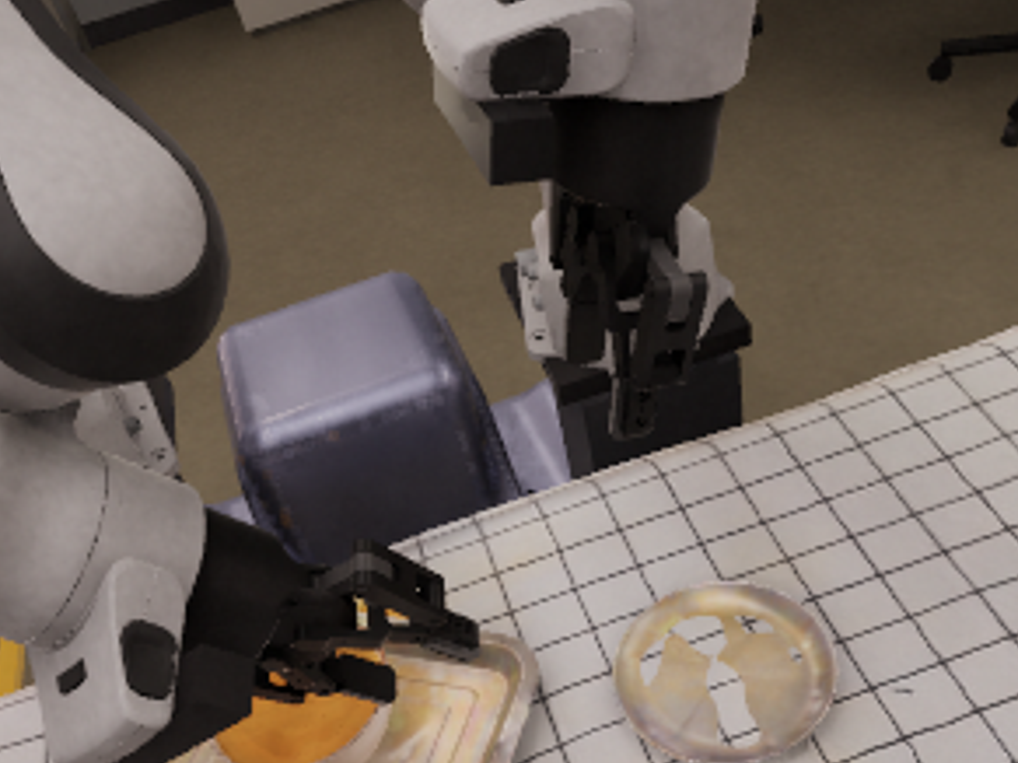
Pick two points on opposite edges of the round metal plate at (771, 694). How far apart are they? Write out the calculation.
Actual size ≈ 14.0 cm
Opposite edges: (613, 673), (838, 673)
Size in the image = 838 − 613 = 225 px
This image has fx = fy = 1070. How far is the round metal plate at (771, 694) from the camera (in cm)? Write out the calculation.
Depth = focal length × actual size ÷ size in the image = 1070 × 14.0 ÷ 225 = 66.6 cm
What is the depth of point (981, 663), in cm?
65.3
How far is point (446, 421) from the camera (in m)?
0.93
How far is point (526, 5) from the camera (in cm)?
40.1
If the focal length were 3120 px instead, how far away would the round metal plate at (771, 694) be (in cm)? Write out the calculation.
Depth = focal length × actual size ÷ size in the image = 3120 × 14.0 ÷ 225 = 194.1 cm
